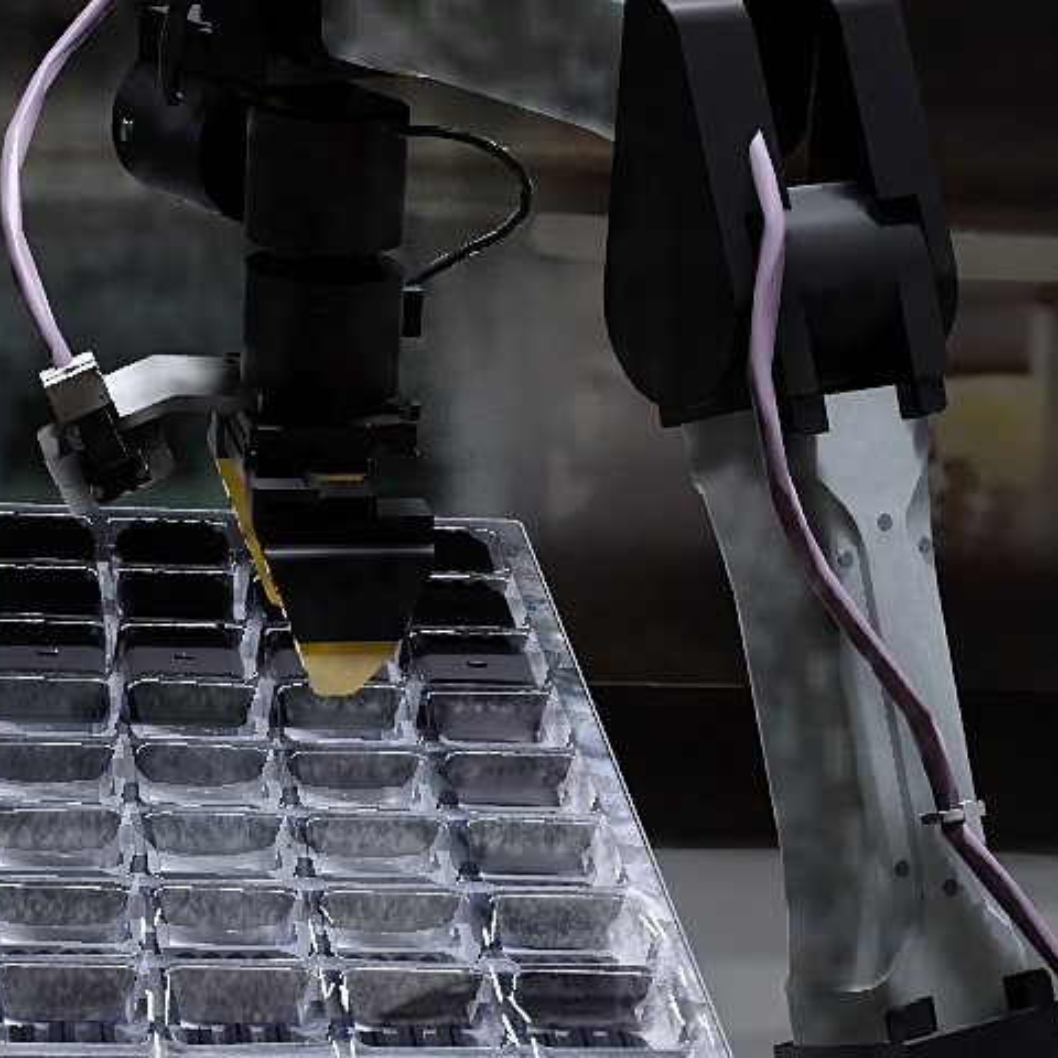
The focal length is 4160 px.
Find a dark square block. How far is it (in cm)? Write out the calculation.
Pixel: (148, 649)
Edges: (119, 650), (240, 653)
Span in the image = sqrt((240 - 119)^2 + (653 - 650)^2) = 121 px
Actual span: about 4.9 cm
Distance = focal length * actual span / span in the image = 4160 * 4.9 / 121 = 168.5 cm
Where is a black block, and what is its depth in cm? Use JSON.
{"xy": [76, 543], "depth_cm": 179.7}
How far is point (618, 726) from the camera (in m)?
1.886
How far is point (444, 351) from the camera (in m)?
1.873
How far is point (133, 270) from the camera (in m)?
1.837
